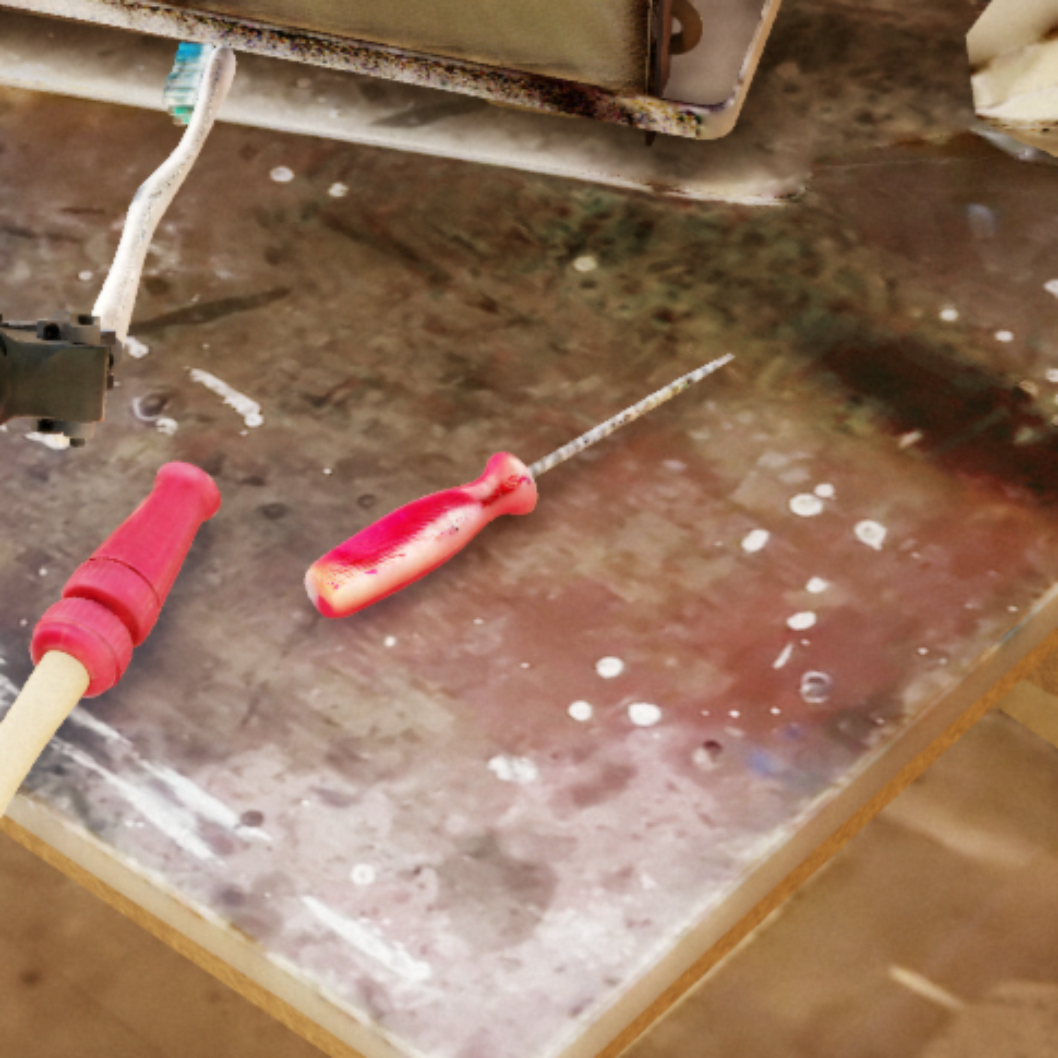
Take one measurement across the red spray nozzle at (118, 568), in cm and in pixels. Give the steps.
Actual span ~ 2.9 cm
Edges: (93, 552), (165, 598)
Apparent span = sqrt((165 - 93)**2 + (598 - 552)**2) = 85 px
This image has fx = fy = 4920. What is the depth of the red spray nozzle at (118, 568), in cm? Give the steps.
Distance = focal length * actual span / apparent span = 4920 * 2.9 / 85 = 167.9 cm
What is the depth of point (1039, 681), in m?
2.416
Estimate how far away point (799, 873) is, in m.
1.721
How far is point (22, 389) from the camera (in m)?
1.565
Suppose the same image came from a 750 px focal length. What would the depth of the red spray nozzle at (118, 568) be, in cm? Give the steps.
Distance = focal length * actual span / apparent span = 750 * 2.9 / 85 = 25.6 cm
